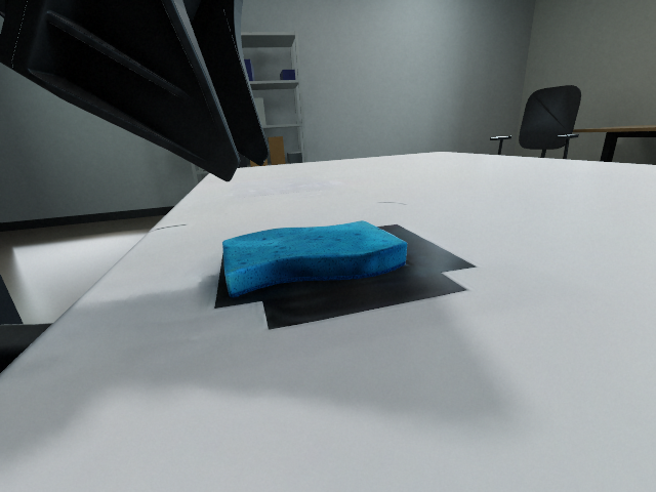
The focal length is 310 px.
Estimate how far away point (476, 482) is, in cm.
7.6
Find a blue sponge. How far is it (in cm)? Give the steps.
Position in the image: (359, 249)
Edges: (224, 267), (402, 240)
Apparent size = sqrt((402 - 224)**2 + (267 - 240)**2) = 180 px
Actual size ~ 10.9 cm
Depth = focal length * actual size / apparent size = 310 * 10.9 / 180 = 18.8 cm
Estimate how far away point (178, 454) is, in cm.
8.7
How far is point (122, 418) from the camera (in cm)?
9.9
